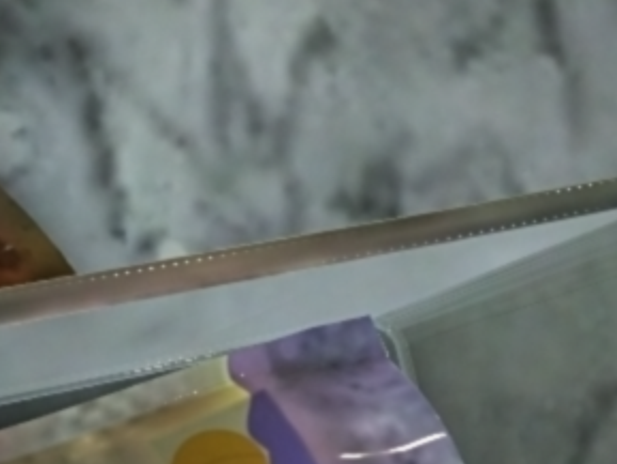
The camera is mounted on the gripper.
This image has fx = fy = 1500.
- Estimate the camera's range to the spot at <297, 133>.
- 297mm
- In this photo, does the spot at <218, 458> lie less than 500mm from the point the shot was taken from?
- Yes
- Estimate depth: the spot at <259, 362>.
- 268mm
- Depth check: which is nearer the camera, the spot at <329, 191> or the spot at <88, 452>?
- The spot at <88, 452>
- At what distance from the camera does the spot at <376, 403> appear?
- 262mm
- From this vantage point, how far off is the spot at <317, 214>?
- 296mm
